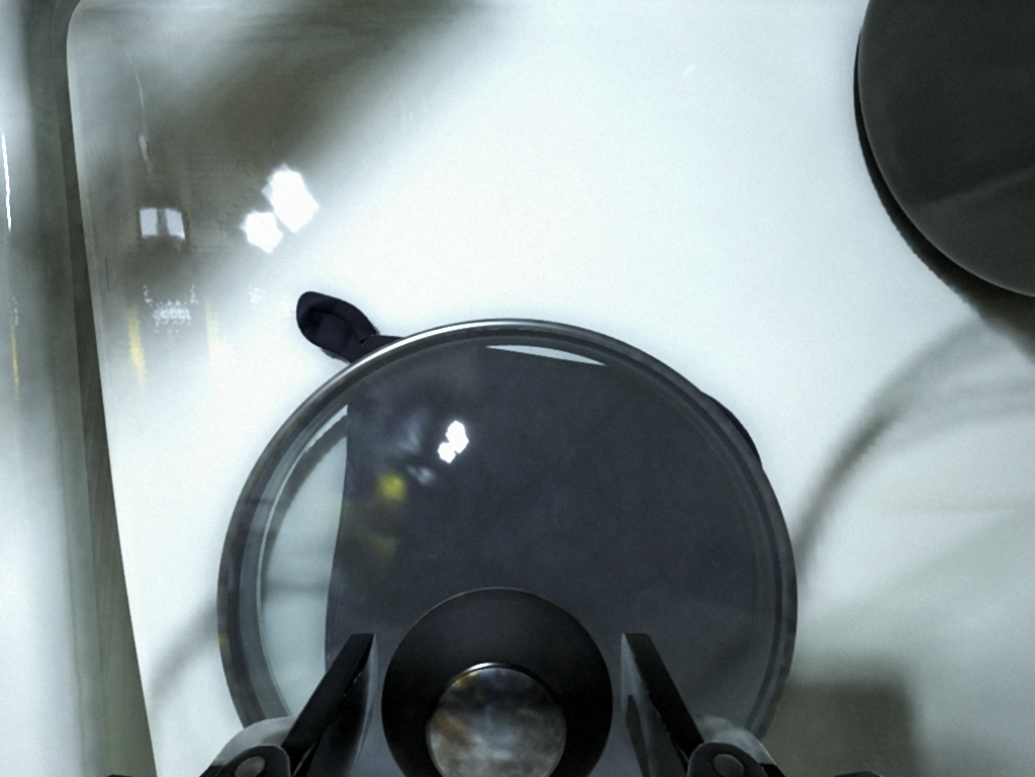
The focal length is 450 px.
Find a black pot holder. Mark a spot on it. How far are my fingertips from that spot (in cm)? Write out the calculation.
Where the fingertips would meet: at (502, 656), depth: about 12.3 cm
Black pot holder: at (326, 322), depth: about 15.6 cm
Forward = object depth - fingertip depth = 15.6 - 12.3 = 3.3 cm
Right of the fingertips: about -6.2 cm
Down from the fingertips: about -9.6 cm
Straight-line distance = sqrt(forward^2 + right^2 + down^2) = sqrt(3.3^2 + (-6.2)^2 + (-9.6)^2) = 11.9 cm
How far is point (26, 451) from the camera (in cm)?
14.4
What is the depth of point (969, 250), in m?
0.172
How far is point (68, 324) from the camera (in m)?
0.155
